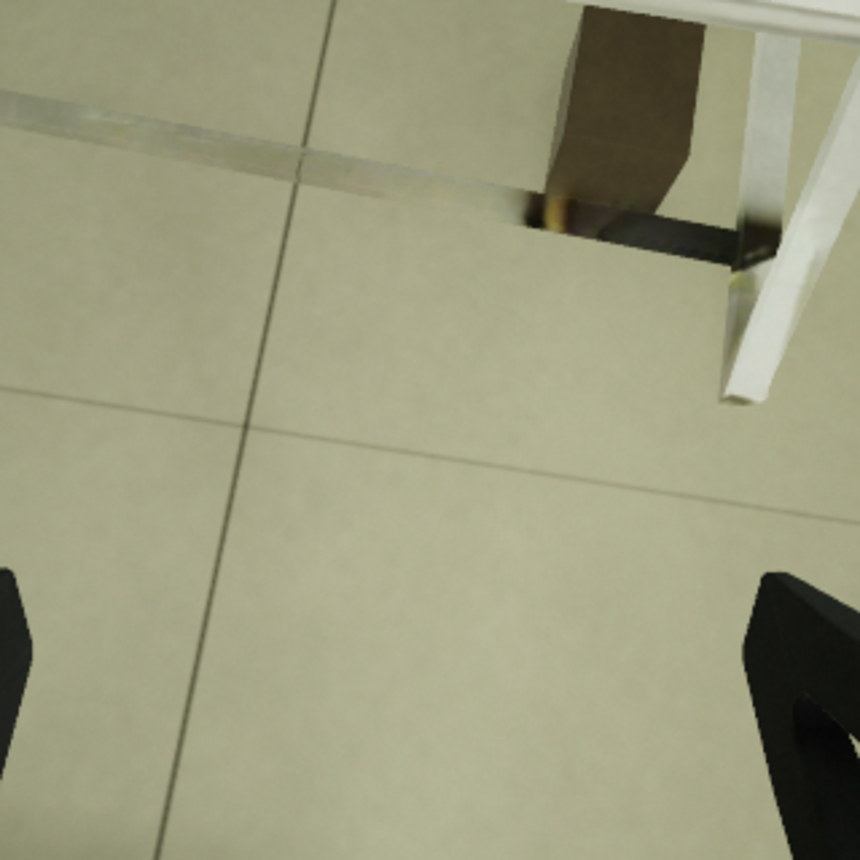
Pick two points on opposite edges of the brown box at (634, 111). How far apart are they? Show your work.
True span: about 16.4 cm
Edges: (559, 98), (692, 121)
Apparent span = sqrt((692 - 559)^2 + (121 - 98)^2) = 135 px
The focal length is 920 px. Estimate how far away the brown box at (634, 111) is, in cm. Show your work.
Distance from the camera = focal length * true span / apparent span = 920 * 16.4 / 135 = 111.8 cm
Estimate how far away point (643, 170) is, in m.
1.090
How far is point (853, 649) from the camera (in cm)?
9.0
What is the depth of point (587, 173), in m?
1.118
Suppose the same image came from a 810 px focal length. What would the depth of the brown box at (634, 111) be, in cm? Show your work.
Distance from the camera = focal length * true span / apparent span = 810 * 16.4 / 135 = 98.4 cm
